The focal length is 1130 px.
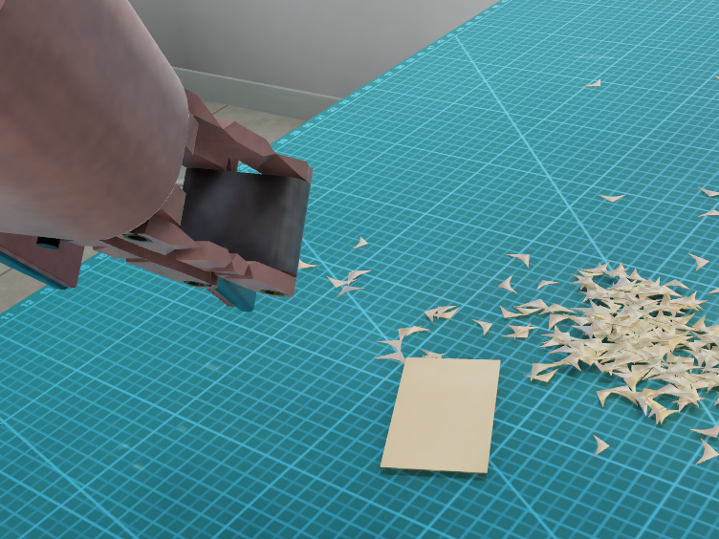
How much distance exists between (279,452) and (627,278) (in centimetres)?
14.9

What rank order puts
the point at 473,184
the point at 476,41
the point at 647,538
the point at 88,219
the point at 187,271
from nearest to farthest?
the point at 88,219
the point at 187,271
the point at 647,538
the point at 473,184
the point at 476,41

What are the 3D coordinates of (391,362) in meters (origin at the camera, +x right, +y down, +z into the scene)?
(0.011, 0.032, 0.394)

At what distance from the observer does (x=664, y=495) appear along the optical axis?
32.7 centimetres

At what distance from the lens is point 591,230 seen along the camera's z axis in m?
0.454

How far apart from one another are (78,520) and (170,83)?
0.612ft

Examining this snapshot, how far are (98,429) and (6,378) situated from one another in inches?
2.09

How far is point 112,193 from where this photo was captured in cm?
19.0

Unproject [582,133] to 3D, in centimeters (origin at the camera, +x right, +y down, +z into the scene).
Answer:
(10.3, -6.3, 52.8)

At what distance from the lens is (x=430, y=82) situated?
23.61 inches

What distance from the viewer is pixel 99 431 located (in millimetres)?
378

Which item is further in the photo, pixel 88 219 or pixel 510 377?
pixel 510 377

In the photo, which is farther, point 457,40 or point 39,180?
point 457,40

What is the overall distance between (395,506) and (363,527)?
0.039ft

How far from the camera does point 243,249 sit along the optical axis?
0.259 meters

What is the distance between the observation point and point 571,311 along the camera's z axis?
406mm

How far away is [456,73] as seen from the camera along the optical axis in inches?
23.89
